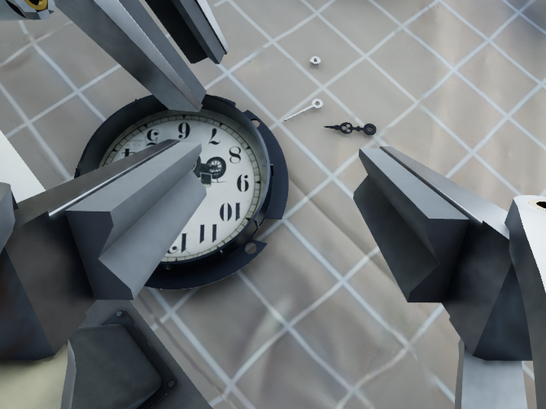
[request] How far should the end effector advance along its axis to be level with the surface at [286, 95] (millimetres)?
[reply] The surface at [286, 95]: 123 mm.
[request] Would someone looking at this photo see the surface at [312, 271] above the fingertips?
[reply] No.
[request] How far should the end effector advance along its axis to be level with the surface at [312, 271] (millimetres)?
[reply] The surface at [312, 271]: 40 mm.
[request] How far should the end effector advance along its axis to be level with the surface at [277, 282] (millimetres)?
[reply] The surface at [277, 282]: 35 mm.
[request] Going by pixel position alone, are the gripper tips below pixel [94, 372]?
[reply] No.
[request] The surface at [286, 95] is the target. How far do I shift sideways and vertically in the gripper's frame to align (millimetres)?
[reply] The sideways and vertical offset from the gripper's axis to the surface at [286, 95] is 2 mm to the right and 19 mm up.
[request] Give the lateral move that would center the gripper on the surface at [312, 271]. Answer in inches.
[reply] 0.6 in to the right to line up with the surface at [312, 271].
